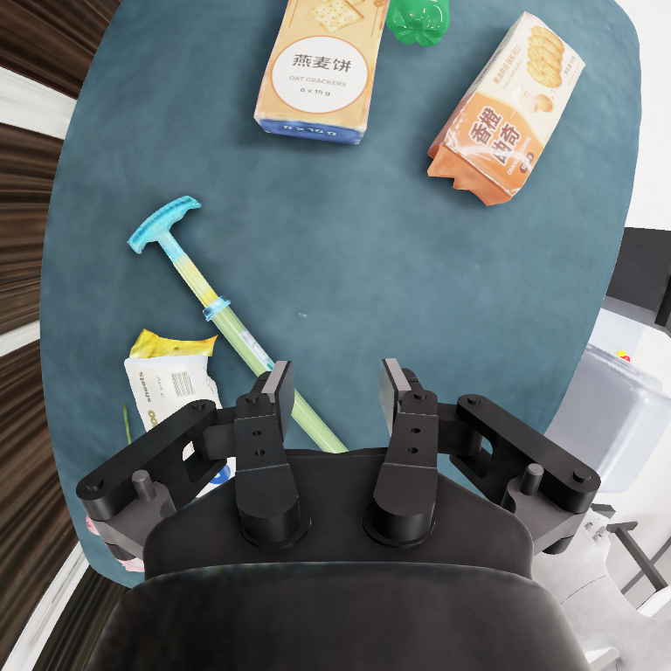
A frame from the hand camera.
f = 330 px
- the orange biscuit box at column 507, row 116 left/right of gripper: right
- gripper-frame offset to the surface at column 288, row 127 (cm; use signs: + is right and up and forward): (-4.3, 17.1, 16.5)
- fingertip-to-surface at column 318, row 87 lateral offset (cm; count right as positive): -1.6
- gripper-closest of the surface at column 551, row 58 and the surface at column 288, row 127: surface at column 288, row 127
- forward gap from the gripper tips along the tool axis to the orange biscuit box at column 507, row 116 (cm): 14.6
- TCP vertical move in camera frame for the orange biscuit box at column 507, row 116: up
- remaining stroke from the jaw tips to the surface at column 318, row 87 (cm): 14.4
